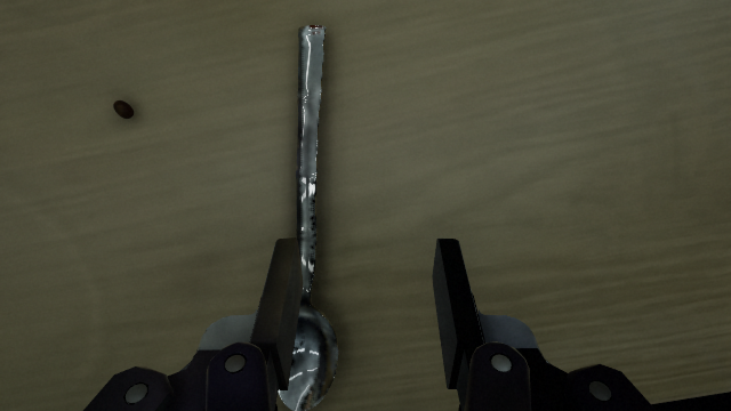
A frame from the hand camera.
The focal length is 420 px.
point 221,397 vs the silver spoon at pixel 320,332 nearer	point 221,397
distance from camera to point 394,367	20.6 cm
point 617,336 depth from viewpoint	20.2 cm
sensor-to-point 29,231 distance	19.3 cm
